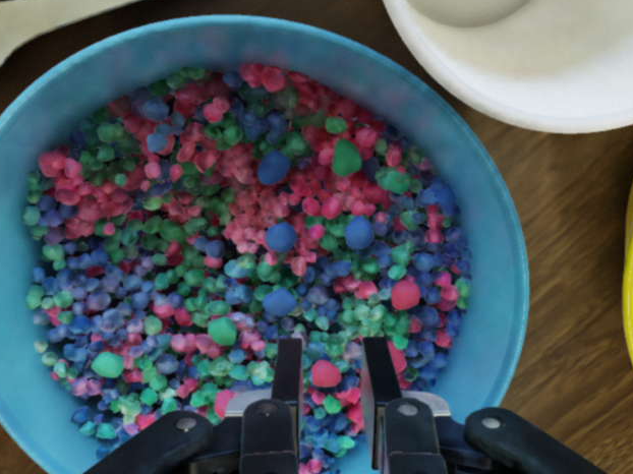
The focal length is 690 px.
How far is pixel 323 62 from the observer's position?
0.196 meters

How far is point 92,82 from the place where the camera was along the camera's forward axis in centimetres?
19.5

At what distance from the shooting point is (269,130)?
0.227 m

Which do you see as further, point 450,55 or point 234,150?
point 234,150

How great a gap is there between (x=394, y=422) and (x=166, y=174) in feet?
0.370

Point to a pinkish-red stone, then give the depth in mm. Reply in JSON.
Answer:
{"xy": [323, 367], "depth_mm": 234}

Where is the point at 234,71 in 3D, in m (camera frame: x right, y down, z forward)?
(-0.025, -0.050, 0.209)

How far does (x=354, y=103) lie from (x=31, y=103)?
95mm

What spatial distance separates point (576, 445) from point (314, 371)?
0.143 m

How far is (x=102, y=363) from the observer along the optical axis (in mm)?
230

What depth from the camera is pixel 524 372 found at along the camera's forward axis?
0.292 metres

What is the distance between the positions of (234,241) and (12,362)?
83mm

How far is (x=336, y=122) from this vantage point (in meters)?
0.215

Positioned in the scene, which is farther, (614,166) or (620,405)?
(620,405)

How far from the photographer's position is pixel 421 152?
8.53 inches

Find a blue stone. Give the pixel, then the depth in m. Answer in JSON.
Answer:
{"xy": [357, 230], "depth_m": 0.220}

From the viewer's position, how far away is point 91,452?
237 millimetres

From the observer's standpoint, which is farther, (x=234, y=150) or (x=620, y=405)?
(x=620, y=405)

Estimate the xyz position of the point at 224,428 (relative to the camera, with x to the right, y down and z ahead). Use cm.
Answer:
(-2.2, 4.6, 16.4)
